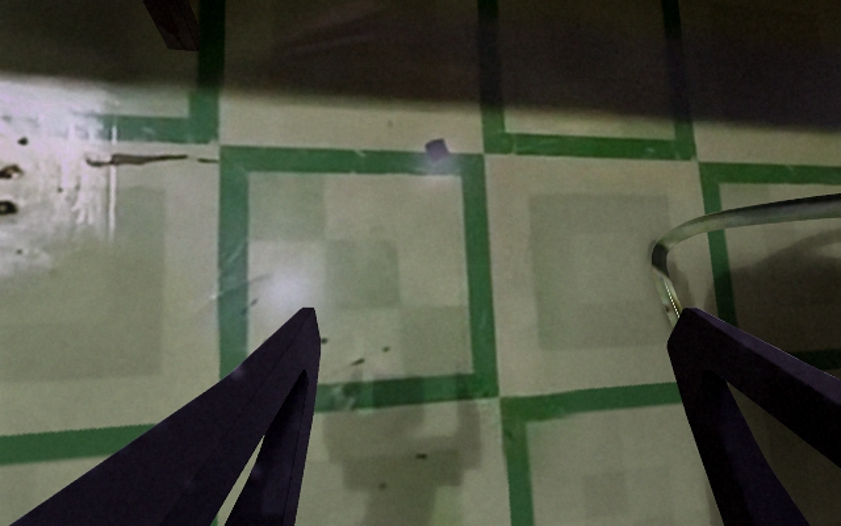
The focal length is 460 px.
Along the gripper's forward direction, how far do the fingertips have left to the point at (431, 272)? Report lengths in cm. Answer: roughly 32.2 centimetres
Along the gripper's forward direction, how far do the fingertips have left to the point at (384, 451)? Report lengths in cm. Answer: roughly 17.8 centimetres
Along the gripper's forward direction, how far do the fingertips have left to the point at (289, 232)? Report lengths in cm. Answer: roughly 32.9 centimetres
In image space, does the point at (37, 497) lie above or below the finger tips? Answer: below
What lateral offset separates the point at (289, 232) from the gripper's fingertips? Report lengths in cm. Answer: left by 16.0 centimetres
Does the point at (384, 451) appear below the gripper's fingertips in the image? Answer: yes
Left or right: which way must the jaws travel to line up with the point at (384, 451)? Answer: left
